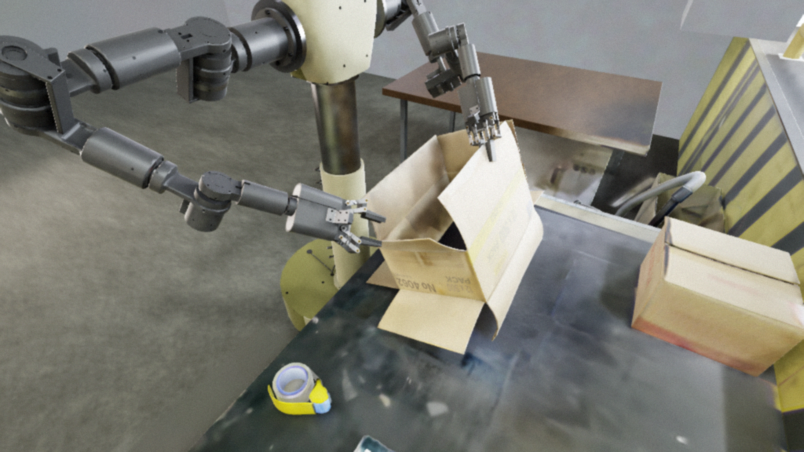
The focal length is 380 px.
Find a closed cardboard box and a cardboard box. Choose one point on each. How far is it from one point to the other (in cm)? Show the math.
Closed cardboard box: pixel (761, 301), depth: about 90.4 cm
Cardboard box: pixel (448, 162), depth: about 132.7 cm
Gap in the image plane: about 80.5 cm
Depth gap = 132.7 - 90.4 = 42.3 cm
Distance = sqrt(gap in the image plane^2 + depth gap^2) = sqrt(80.5^2 + 42.3^2) = 90.9 cm
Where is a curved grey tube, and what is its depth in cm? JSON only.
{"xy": [693, 182], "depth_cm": 142.4}
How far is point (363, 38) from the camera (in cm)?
107.0
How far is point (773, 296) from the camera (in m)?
0.917
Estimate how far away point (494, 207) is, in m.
1.001
